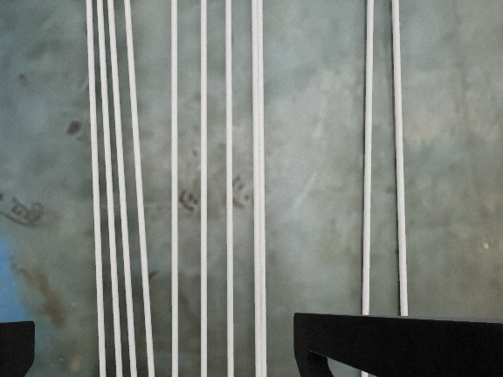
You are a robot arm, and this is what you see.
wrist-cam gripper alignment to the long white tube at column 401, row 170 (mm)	96 to the right and 59 up
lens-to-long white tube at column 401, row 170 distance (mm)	121
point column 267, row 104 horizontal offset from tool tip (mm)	40 to the right
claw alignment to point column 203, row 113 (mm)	12 to the right and 84 up
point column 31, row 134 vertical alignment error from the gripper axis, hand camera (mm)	75 up
